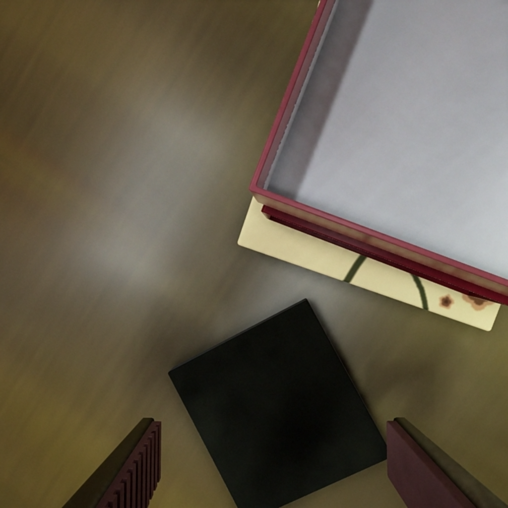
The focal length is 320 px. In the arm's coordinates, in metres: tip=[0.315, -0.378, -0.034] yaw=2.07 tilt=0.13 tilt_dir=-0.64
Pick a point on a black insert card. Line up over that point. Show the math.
Black insert card: at (283, 448)
Spot straight below the gripper: (275, 398)
Error right in the image ≈ 0.004 m
Error up in the image ≈ -0.023 m
Image right, in the arm's axes = (cos(yaw), sin(yaw)) = (cos(2.07), sin(2.07)) = (-0.479, 0.878)
Image up, in the arm's axes = (-sin(yaw), cos(yaw)) = (-0.878, -0.479)
Move = error right × image right + error up × image up = 0.004 × (-0.479, 0.878) + (-0.023) × (-0.878, -0.479) = (0.018, 0.015) m
New position = tip + move = (0.315, -0.378) + (0.018, 0.015) = (0.333, -0.363) m
Distance to move = √(0.018² + 0.015²) = 0.023 m
Lined up to begin with (within 0.02 m)? 0.023 ≥ 0.02, so no
